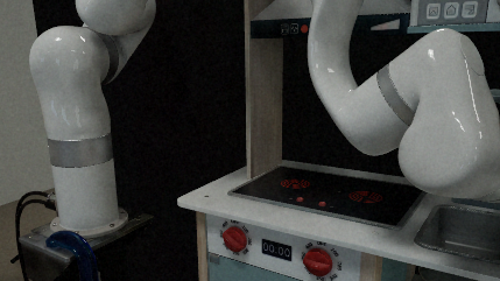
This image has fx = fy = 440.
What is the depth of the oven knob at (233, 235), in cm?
66.9
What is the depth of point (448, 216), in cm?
64.1
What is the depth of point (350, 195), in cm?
69.6
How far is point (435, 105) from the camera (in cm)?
38.7
